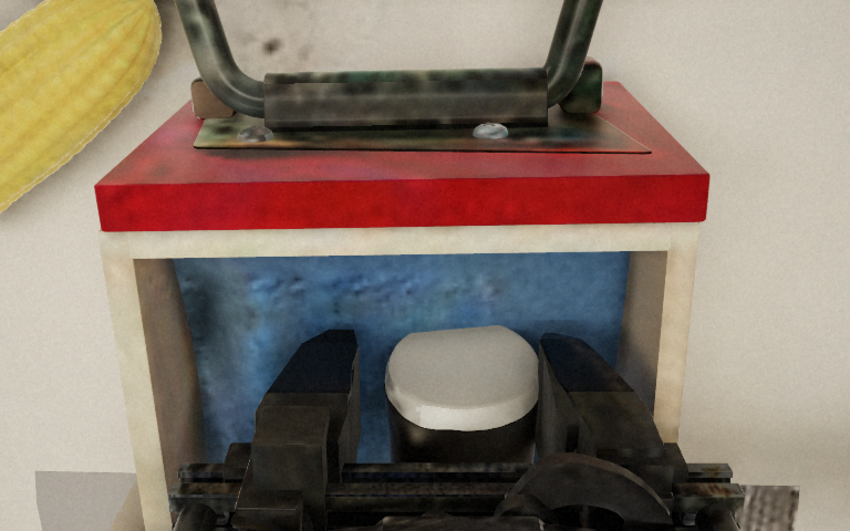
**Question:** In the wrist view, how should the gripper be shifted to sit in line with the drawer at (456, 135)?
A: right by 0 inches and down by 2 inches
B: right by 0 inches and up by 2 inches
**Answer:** B

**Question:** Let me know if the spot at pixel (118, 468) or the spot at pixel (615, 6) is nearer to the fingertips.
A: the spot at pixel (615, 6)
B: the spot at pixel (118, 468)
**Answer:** A

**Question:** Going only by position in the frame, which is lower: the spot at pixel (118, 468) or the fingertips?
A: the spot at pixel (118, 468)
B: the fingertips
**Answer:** A

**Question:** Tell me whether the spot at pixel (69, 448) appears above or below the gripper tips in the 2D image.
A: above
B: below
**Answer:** B

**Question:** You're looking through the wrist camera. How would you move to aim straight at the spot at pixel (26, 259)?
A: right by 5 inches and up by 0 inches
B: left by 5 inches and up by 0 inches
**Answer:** B

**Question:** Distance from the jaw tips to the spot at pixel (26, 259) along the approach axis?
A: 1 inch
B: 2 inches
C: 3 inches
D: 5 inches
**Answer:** C

